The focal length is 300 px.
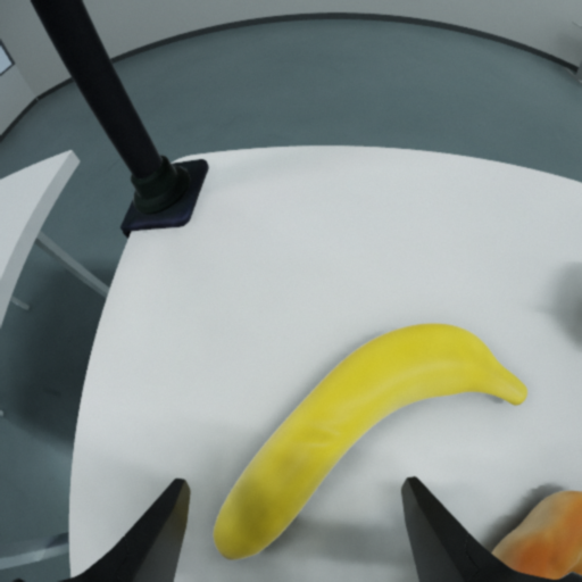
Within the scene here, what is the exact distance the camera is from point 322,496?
131 mm

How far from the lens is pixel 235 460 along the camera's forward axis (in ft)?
0.471

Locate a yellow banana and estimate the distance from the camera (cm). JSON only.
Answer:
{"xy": [335, 402], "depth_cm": 12.3}

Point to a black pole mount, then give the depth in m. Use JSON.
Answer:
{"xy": [155, 192], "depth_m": 0.211}

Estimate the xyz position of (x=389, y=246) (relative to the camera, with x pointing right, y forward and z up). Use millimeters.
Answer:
(65, 190, 30)

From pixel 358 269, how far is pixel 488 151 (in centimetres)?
162.8

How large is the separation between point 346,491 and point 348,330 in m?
0.090

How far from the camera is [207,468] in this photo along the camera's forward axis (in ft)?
0.468

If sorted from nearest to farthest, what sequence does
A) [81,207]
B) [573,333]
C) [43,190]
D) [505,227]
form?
1. [573,333]
2. [505,227]
3. [43,190]
4. [81,207]

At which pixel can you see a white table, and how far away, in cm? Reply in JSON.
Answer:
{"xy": [24, 208], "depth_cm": 28.3}

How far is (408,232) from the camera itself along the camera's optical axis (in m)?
0.193

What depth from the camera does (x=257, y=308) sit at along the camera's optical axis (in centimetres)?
18.1

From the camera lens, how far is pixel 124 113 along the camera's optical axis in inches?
6.01

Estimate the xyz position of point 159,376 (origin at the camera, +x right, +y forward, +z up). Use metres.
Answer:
(-0.081, 0.169, -0.053)

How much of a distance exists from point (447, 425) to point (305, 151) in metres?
0.230

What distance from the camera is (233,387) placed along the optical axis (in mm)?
162

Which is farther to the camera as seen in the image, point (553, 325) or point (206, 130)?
point (206, 130)

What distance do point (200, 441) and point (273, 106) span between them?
1.844 meters

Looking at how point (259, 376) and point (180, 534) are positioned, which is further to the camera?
point (259, 376)

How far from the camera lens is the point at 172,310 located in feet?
0.615
